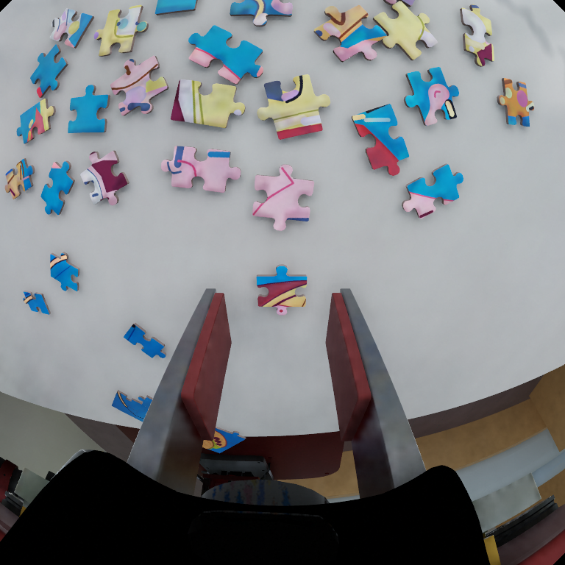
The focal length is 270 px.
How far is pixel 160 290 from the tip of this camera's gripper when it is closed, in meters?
0.058

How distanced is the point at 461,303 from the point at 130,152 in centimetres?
16.3

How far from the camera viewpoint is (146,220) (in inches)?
3.77

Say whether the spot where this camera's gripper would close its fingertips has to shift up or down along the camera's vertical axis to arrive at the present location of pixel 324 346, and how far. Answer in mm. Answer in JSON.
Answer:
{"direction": "down", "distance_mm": 19}

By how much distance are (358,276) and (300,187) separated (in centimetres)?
4.4

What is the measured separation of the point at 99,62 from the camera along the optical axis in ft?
0.198

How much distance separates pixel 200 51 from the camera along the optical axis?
62 millimetres

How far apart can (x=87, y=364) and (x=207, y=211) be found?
143mm

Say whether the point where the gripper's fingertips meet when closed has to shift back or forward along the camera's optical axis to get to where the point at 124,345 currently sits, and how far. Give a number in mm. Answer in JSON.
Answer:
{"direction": "forward", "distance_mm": 39}

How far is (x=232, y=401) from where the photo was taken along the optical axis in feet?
0.511

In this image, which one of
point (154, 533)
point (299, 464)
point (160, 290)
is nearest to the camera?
point (154, 533)

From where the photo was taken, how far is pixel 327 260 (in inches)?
4.14

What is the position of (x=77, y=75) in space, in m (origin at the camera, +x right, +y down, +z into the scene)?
(-0.081, -0.082, 0.061)

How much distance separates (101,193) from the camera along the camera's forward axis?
87mm

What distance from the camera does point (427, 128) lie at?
7.6 cm

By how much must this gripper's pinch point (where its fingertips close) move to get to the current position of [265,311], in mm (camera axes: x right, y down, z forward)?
(-6, 0, 25)

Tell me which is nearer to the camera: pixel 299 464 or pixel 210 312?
pixel 210 312

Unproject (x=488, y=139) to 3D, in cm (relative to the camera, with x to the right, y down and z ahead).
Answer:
(8.2, -5.7, 7.5)

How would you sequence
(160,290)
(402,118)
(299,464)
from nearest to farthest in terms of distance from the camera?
(402,118), (160,290), (299,464)

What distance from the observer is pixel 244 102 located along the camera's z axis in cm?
7.5

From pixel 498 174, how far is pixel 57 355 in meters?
0.282

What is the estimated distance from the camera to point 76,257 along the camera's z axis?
10.4cm

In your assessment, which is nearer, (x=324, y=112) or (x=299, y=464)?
(x=324, y=112)

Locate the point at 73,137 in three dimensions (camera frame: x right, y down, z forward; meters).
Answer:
(-0.085, -0.059, 0.075)

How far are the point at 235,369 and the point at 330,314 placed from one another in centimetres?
7.4

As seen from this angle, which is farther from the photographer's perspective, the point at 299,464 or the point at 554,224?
the point at 299,464

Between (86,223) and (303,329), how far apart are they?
0.365 feet
